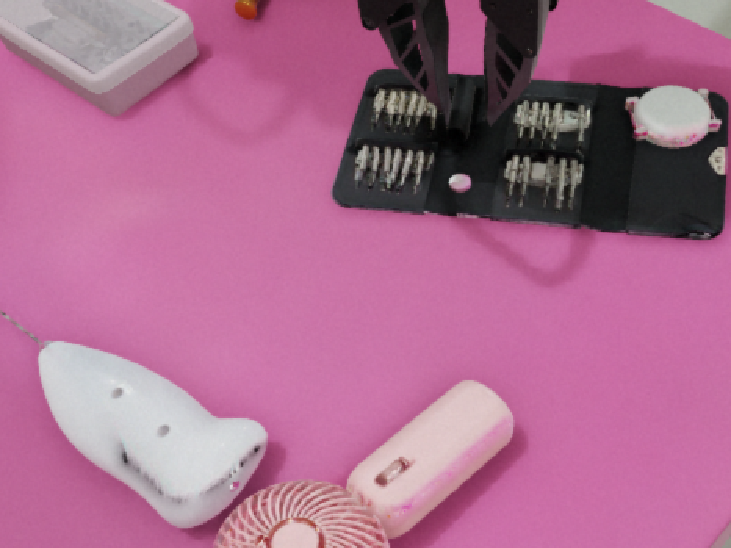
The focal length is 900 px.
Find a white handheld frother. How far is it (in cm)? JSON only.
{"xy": [130, 401], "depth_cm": 38.9}
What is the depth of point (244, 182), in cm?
49.5
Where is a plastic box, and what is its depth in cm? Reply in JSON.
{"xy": [54, 7], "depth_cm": 53.4}
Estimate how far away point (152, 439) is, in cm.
37.8
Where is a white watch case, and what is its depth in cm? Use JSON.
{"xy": [653, 124], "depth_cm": 48.6}
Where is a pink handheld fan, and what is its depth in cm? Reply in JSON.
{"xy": [291, 537], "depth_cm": 33.6}
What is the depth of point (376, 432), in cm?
41.1
